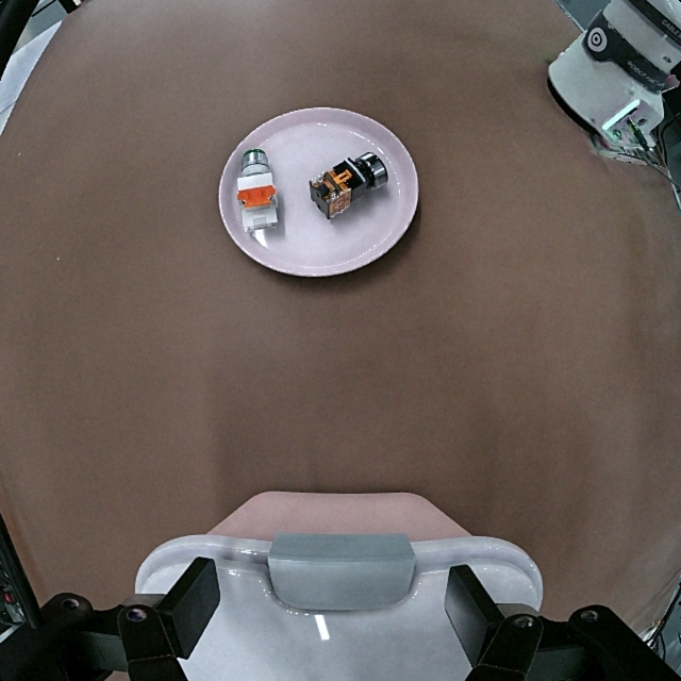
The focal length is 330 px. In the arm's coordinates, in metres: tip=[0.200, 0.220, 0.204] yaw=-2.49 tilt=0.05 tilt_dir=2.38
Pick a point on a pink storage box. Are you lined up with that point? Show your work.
Pink storage box: at (366, 565)
Spot straight below the gripper: (334, 455)
Error right in the picture ≈ 0.016 m
Error up in the picture ≈ -0.006 m
Picture right, in the arm's axes = (cos(yaw), sin(yaw)) = (cos(-2.49), sin(-2.49)) = (-0.795, -0.606)
Picture up, in the arm's axes = (-sin(yaw), cos(yaw)) = (0.606, -0.795)
Move = error right × picture right + error up × picture up = 0.016 × (-0.795, -0.606) + (-0.006) × (0.606, -0.795) = (-0.016, -0.005) m
Target = tip + move = (0.200, 0.220) + (-0.016, -0.005) = (0.184, 0.215) m
Distance to move = √((-0.016)² + (-0.005)²) = 0.017 m
Lined up (within 0.02 m)? 0.017 < 0.02, so yes
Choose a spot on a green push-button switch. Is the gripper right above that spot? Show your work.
Green push-button switch: at (250, 195)
Spot straight below the gripper: (334, 455)
Error right in the picture ≈ -0.071 m
Error up in the picture ≈ 0.227 m
Picture right, in the arm's axes = (cos(yaw), sin(yaw)) = (cos(-2.49), sin(-2.49)) = (-0.795, -0.606)
Picture up, in the arm's axes = (-sin(yaw), cos(yaw)) = (0.606, -0.795)
Move = error right × picture right + error up × picture up = -0.071 × (-0.795, -0.606) + 0.227 × (0.606, -0.795) = (0.194, -0.137) m
Target = tip + move = (0.200, 0.220) + (0.194, -0.137) = (0.394, 0.083) m
Distance to move = √(0.194² + (-0.137)²) = 0.237 m
Lined up (within 0.02 m)? 0.237 ≥ 0.02, so no
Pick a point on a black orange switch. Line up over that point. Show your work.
Black orange switch: at (375, 175)
Spot straight below the gripper: (334, 455)
Error right in the picture ≈ 0.036 m
Error up in the picture ≈ 0.245 m
Picture right, in the arm's axes = (cos(yaw), sin(yaw)) = (cos(-2.49), sin(-2.49)) = (-0.795, -0.606)
Picture up, in the arm's axes = (-sin(yaw), cos(yaw)) = (0.606, -0.795)
Move = error right × picture right + error up × picture up = 0.036 × (-0.795, -0.606) + 0.245 × (0.606, -0.795) = (0.120, -0.217) m
Target = tip + move = (0.200, 0.220) + (0.120, -0.217) = (0.320, 0.003) m
Distance to move = √(0.120² + (-0.217)²) = 0.248 m
Lined up before moving (within 0.02 m)? 0.248 ≥ 0.02, so no
